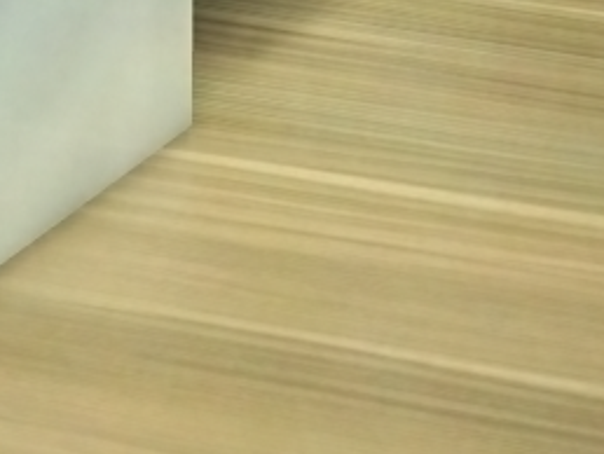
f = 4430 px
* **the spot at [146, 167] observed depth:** 6.4 feet
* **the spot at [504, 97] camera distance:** 6.7 feet
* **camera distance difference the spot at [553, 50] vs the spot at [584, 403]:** 1.3 feet
